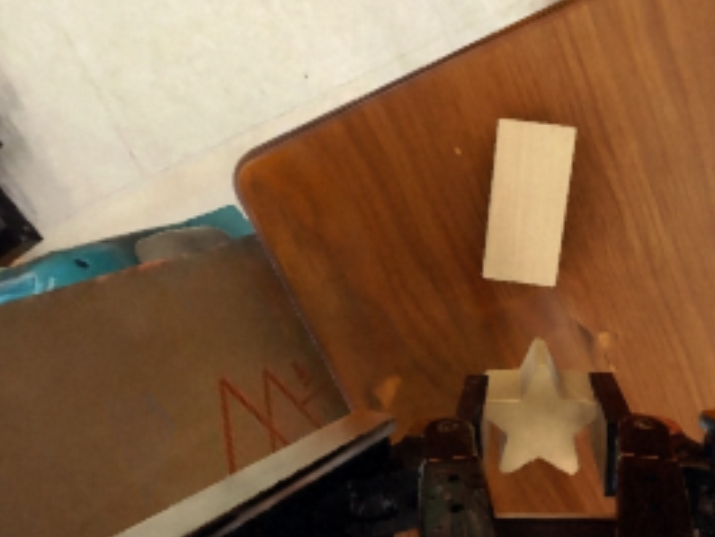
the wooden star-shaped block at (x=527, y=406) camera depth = 14.1 centimetres.
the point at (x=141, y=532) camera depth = 9.2 centimetres.
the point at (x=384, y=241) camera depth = 24.7 centimetres.
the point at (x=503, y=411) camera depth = 14.3 centimetres.
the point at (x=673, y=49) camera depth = 19.4 centimetres.
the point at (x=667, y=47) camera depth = 19.5 centimetres.
